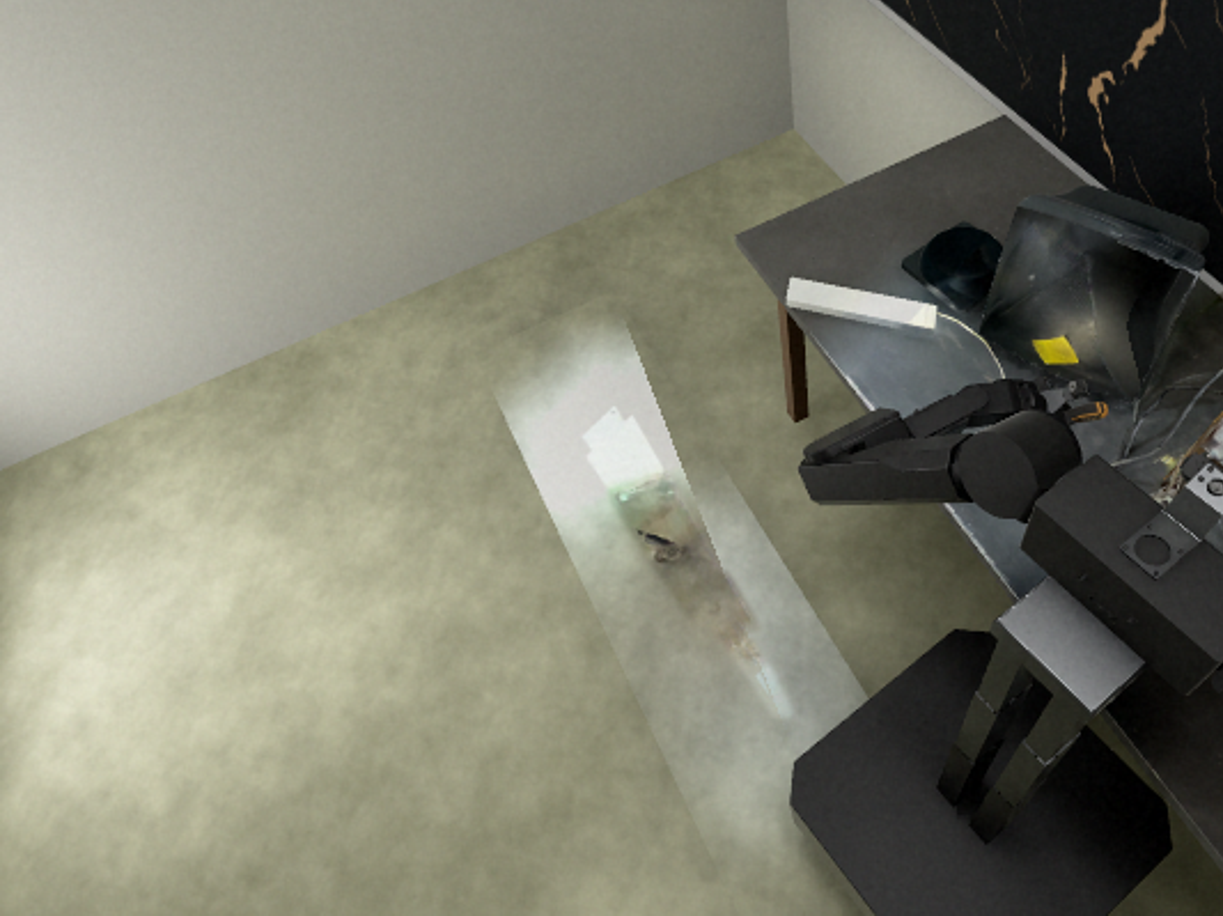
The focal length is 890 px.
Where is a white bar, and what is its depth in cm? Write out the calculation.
Position in the image: (868, 301)
Opposite edges: (787, 291), (935, 321)
Size in the image = sqrt((935 - 787)^2 + (321 - 291)^2) = 151 px
Actual size: about 33.1 cm
Distance from the camera = focal length * actual size / size in the image = 890 * 33.1 / 151 = 195.1 cm
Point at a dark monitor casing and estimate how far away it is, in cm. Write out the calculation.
Position in the image: (1114, 322)
Opposite edges: (1058, 375), (1124, 197)
Size in the image = sqrt((1124 - 1058)^2 + (375 - 197)^2) = 190 px
Actual size: about 37.8 cm
Distance from the camera = focal length * actual size / size in the image = 890 * 37.8 / 190 = 177.1 cm
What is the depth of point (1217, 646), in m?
0.959
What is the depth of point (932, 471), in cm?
123.3
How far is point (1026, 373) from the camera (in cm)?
182.1
